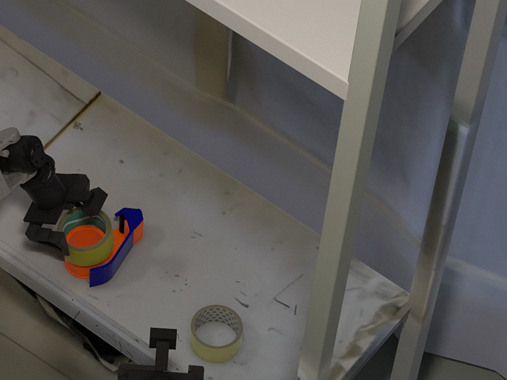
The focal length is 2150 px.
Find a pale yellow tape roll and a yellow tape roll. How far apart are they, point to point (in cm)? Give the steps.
Pale yellow tape roll: pixel (229, 316), depth ~ 366.7 cm
Yellow tape roll: pixel (67, 223), depth ~ 370.0 cm
Difference in the image plane ~ 32.0 cm
Depth difference = 370.0 - 366.7 = 3.3 cm
Distance = sqrt(difference in the image plane**2 + depth difference**2) = sqrt(32.0**2 + 3.3**2) = 32.2 cm
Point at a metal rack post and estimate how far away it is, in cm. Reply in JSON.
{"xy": [335, 277], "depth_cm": 308.9}
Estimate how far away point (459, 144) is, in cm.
333.2
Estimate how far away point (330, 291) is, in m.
3.122
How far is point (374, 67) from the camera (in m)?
2.690
